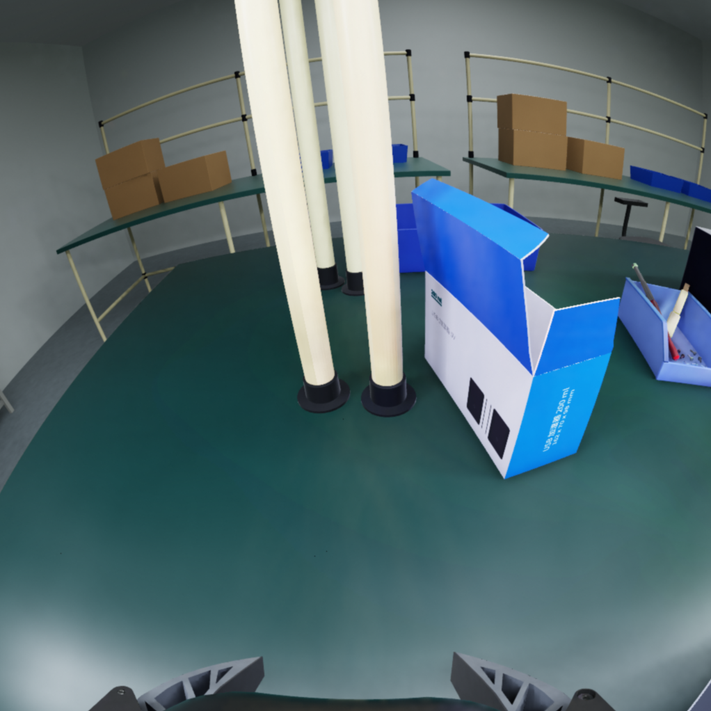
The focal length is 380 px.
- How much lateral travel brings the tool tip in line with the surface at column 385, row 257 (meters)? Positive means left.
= -0.020
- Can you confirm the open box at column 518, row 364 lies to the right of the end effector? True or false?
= True.
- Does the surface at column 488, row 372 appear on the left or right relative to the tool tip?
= right
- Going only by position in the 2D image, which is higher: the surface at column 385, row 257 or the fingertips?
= The surface at column 385, row 257.
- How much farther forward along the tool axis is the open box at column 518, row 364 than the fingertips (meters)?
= 0.074
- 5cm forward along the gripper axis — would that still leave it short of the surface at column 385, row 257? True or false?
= True.
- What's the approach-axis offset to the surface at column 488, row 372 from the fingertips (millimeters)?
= 118
